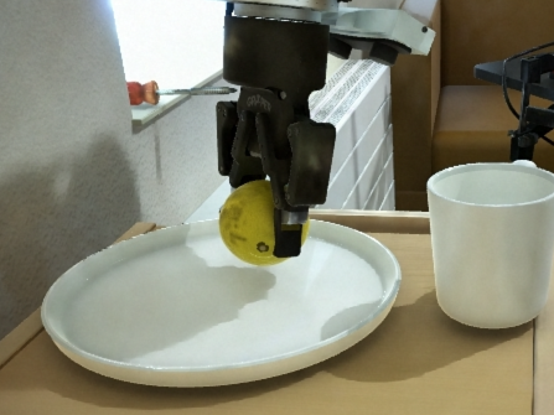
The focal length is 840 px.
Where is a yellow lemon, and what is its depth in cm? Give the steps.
Pixel: (253, 244)
Edges: (239, 187), (259, 266)
Size in pixels = sqrt((259 - 239)**2 + (266 - 187)**2) = 81 px
Real size ~ 6.1 cm
Distance = focal length * real size / size in pixels = 840 * 6.1 / 81 = 63.3 cm
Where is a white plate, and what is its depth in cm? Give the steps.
Pixel: (197, 300)
Edges: (43, 324), (400, 279)
Size in pixels = sqrt((400 - 43)**2 + (324 - 279)**2) = 360 px
Real size ~ 25.9 cm
Distance = focal length * real size / size in pixels = 840 * 25.9 / 360 = 60.4 cm
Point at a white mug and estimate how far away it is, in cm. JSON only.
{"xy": [513, 227], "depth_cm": 54.1}
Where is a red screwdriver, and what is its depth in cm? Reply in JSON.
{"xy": [153, 91], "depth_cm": 102.9}
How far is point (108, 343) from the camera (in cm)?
57.9
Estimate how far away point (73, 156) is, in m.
0.869
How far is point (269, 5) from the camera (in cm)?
57.2
